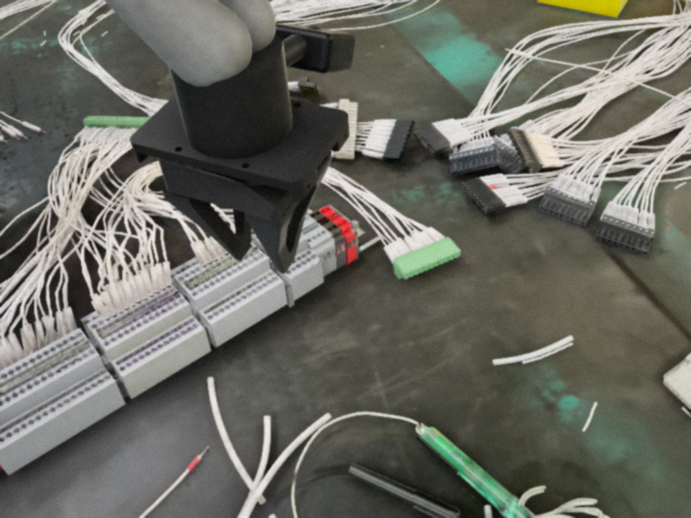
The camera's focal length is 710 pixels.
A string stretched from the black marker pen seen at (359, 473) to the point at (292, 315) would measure 16 centimetres.
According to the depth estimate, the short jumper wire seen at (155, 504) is 47 centimetres from the camera.
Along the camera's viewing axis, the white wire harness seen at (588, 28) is 88 centimetres out.
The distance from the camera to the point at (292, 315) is 58 centimetres.
